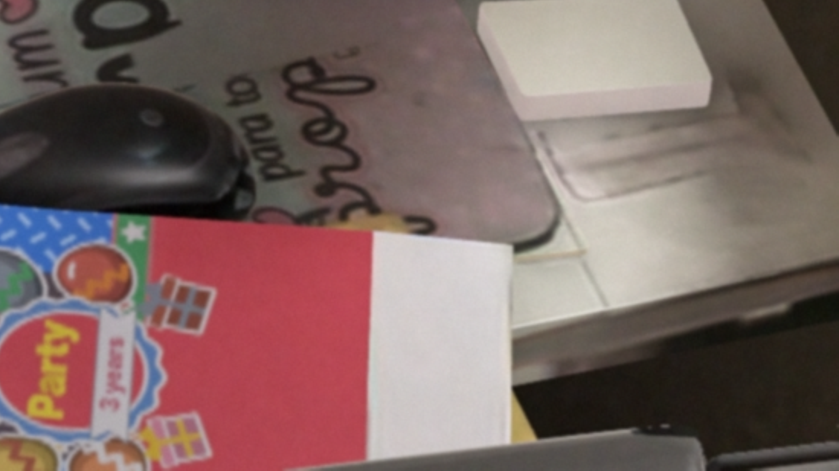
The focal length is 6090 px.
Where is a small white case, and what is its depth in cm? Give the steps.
Pixel: (549, 51)
Opposite edges: (491, 62), (698, 49)
Apparent span = √((698 - 491)² + (62 - 49)²) = 207 px
True span ≈ 6.6 cm
Distance = focal length × true span / apparent span = 6090 × 6.6 / 207 = 194.2 cm
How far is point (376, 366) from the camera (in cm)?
181.4
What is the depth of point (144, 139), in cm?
188.0
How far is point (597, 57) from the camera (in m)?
1.943
